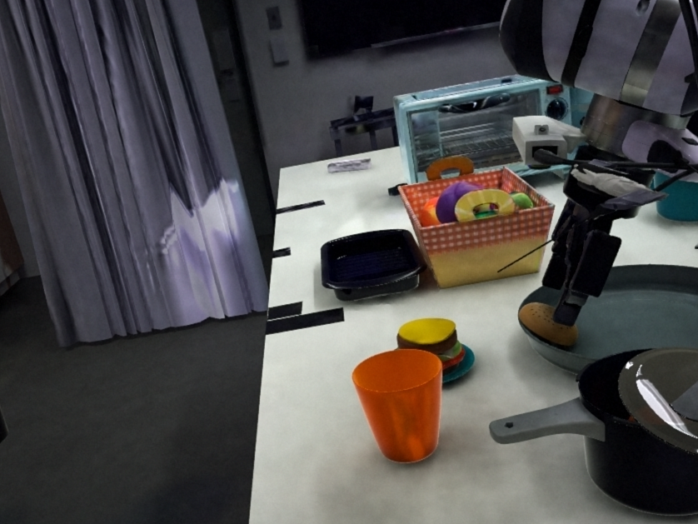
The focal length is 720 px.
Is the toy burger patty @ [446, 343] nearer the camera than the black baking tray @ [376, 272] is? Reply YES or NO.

YES

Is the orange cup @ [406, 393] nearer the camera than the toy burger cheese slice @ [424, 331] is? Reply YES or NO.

YES

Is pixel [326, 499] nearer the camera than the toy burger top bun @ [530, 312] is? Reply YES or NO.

YES

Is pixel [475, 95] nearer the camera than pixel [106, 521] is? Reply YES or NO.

YES

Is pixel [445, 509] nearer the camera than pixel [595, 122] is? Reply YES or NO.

YES

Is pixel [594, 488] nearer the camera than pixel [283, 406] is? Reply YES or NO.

YES

